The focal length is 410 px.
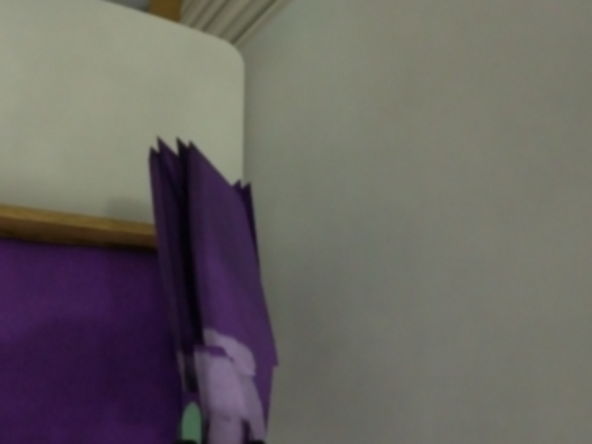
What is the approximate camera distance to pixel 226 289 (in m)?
0.13

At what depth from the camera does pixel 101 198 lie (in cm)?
29.1

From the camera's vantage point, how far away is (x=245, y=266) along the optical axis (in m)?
0.17

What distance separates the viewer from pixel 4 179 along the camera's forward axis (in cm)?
24.4

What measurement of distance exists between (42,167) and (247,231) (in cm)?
18.7

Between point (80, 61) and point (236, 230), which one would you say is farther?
point (80, 61)

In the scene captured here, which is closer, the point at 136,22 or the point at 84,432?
the point at 84,432

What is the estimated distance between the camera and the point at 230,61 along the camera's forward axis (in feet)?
1.33

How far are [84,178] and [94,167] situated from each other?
1.2 centimetres

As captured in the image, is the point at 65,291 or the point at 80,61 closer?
the point at 65,291

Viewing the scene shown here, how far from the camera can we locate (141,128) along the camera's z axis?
0.33 metres

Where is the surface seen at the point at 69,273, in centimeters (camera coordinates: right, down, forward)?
(-15.4, 3.6, 25.2)

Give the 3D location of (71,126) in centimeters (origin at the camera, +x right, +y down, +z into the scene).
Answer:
(-17.5, -7.7, 28.6)

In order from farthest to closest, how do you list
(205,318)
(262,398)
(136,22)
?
(136,22), (262,398), (205,318)

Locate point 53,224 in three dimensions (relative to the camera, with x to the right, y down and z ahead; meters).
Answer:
(-0.153, 0.001, 0.229)

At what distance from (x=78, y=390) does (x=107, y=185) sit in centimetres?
15.8

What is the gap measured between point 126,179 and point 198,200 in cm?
19.9

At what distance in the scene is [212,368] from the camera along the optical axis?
101mm

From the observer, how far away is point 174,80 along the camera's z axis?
0.36 m

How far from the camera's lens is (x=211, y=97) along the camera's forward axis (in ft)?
1.24

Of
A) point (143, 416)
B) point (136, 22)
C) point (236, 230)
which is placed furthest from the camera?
point (136, 22)

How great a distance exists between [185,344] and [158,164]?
0.07 metres

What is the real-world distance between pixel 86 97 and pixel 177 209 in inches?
8.65
